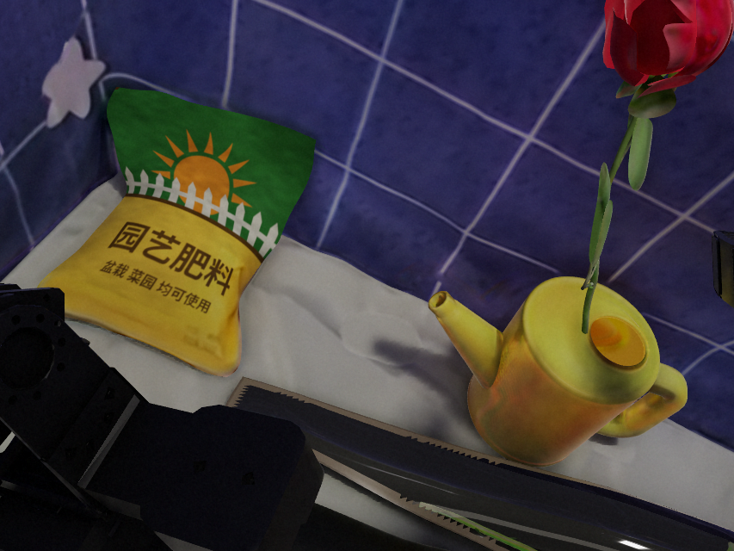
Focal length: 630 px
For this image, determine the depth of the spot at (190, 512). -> ~20.5 centimeters
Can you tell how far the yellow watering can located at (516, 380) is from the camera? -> ~43.5 centimeters
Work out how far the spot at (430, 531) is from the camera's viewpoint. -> ~44.5 centimeters
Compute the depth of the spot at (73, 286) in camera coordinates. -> ~47.4 centimeters
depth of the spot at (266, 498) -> ~20.4 centimeters
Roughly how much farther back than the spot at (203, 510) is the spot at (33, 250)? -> ~30.1 centimeters
